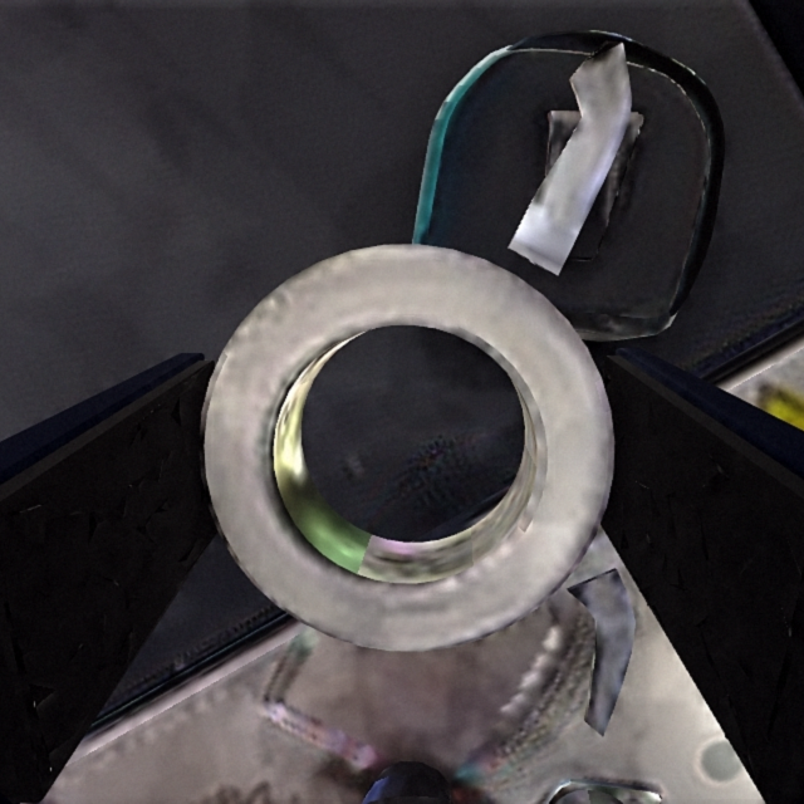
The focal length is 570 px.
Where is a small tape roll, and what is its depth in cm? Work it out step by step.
Pixel: (555, 368)
Edges: (198, 447), (613, 447)
Span in pixels = 613 - 198 = 415 px
Actual span ~ 5.6 cm
Distance = focal length * actual span / span in pixels = 570 * 5.6 / 415 = 7.7 cm
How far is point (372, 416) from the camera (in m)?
0.19
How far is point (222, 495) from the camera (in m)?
0.08
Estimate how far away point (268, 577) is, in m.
0.08
